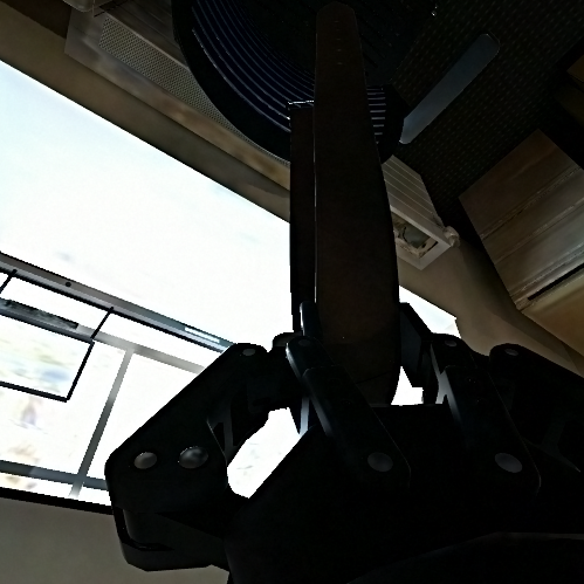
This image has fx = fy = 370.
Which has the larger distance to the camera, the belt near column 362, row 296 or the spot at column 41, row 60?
The spot at column 41, row 60.
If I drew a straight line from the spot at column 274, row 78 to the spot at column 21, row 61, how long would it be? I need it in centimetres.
Around 46.9 centimeters.
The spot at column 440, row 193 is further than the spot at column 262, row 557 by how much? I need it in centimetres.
Around 154.5 centimeters.
